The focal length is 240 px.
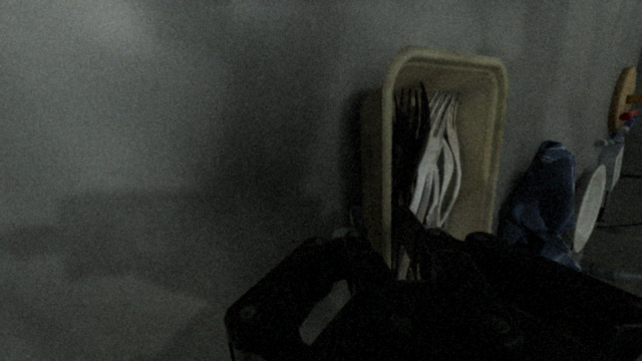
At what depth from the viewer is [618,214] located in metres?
1.299

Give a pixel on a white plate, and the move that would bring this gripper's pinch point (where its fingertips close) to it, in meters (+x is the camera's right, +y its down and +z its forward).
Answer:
(593, 197), offset (0.707, 0.019, 0.502)

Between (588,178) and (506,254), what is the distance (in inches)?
29.17

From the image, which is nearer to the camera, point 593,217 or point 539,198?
point 539,198

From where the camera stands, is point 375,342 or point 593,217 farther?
point 593,217

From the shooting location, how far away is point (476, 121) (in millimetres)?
223

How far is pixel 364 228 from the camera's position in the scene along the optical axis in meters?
0.134

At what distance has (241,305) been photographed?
8.2 centimetres

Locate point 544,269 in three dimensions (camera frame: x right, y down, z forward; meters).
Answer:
(0.083, 0.033, 0.091)

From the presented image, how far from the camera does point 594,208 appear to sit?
0.676 metres

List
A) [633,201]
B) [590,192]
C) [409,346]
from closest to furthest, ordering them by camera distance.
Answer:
[409,346]
[590,192]
[633,201]

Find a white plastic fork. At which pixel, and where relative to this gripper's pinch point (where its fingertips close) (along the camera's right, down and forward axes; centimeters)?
[435, 143], offset (5.8, -5.7, 3.9)

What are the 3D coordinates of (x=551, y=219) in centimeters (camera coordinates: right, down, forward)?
(31.5, 5.3, 33.4)

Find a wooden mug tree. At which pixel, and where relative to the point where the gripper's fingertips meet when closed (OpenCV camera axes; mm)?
[628, 85], offset (754, -271, 462)

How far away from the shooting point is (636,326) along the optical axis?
0.068m

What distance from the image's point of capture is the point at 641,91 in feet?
3.524

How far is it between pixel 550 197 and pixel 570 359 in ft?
1.217

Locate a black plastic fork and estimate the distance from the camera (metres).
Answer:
(407, 193), 0.191 metres

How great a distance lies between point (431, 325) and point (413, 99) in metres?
0.183

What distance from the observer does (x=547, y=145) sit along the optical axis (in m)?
0.412

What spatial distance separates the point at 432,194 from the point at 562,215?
0.767ft
